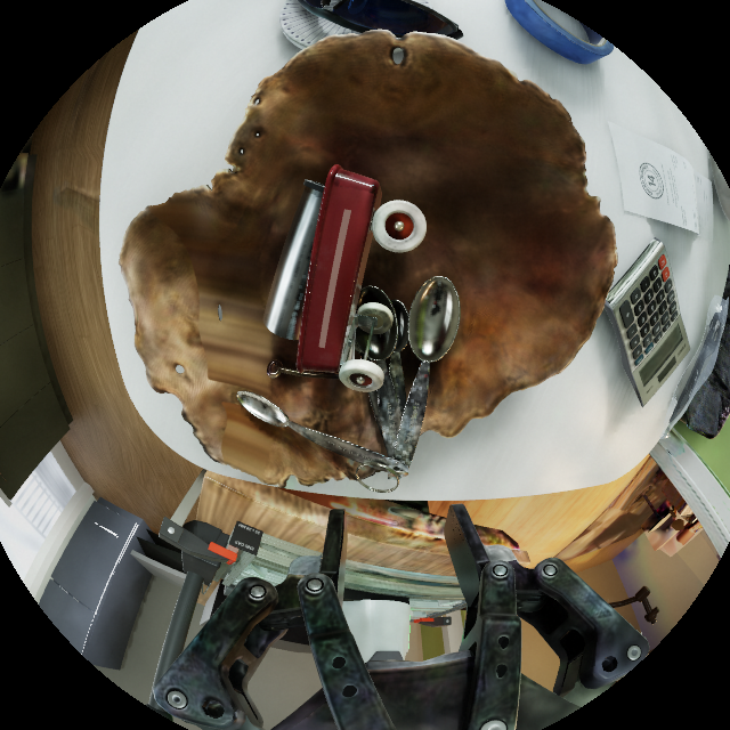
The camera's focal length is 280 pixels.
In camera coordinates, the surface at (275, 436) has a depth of eight inches.
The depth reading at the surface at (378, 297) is six inches.
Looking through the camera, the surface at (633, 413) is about nine inches away.
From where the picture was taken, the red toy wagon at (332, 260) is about four inches away.
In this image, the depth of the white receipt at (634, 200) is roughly five inches.
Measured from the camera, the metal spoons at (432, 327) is seven inches away.
